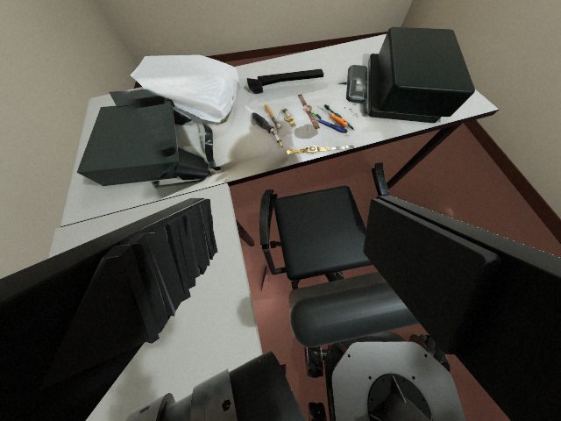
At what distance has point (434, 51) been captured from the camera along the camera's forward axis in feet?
2.207

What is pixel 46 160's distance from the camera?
1095mm

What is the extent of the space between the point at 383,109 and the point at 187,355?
3.443 feet

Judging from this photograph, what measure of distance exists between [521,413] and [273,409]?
3.60 inches

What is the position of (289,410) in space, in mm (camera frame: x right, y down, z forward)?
(4, 96, 82)

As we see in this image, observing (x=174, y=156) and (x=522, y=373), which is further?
(x=174, y=156)

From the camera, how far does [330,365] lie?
2.929 feet

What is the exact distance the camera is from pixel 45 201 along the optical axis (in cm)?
106.0

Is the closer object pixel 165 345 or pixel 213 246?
pixel 213 246

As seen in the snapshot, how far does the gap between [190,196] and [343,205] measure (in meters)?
0.715

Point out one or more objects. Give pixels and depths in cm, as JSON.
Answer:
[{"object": "large dark box", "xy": [434, 66], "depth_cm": 63.7}, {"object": "dark grey electronic gadget", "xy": [357, 77], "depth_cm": 80.4}, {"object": "white plastic bag", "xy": [196, 74], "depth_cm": 67.4}]

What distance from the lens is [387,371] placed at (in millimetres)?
754

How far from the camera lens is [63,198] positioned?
3.789ft

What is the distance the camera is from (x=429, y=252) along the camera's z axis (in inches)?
1.74

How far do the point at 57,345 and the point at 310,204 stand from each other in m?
0.905

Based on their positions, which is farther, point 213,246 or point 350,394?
point 350,394

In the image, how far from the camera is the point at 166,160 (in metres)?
0.596

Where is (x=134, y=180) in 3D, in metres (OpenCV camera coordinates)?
(-0.541, -0.112, 0.631)
